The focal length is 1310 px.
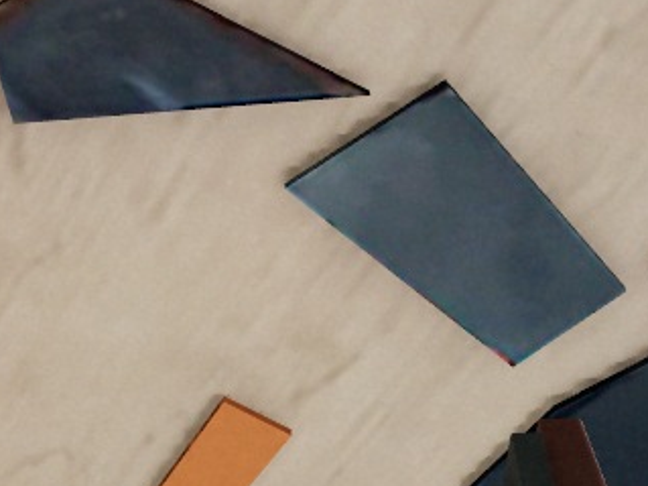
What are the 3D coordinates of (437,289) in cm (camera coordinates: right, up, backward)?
(2.2, -0.9, -25.8)

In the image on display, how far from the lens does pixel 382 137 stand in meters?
0.237

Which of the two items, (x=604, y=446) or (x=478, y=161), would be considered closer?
(x=478, y=161)

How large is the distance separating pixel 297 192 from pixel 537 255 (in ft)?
0.158

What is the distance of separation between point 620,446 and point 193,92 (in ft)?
0.404

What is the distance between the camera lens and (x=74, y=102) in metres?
0.230

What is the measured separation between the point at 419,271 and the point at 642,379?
0.055m

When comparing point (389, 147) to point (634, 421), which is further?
point (634, 421)

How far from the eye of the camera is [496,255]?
0.253 meters

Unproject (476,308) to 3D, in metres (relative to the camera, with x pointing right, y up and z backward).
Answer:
(0.030, -0.013, -0.260)

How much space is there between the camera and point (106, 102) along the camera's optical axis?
23.1 centimetres

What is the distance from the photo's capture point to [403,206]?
246mm

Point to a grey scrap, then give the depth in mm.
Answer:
(389, 200), 245 mm

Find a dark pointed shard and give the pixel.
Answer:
[43,41]

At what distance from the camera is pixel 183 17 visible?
222 millimetres

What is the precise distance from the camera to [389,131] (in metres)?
0.236

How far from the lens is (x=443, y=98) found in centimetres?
23.3
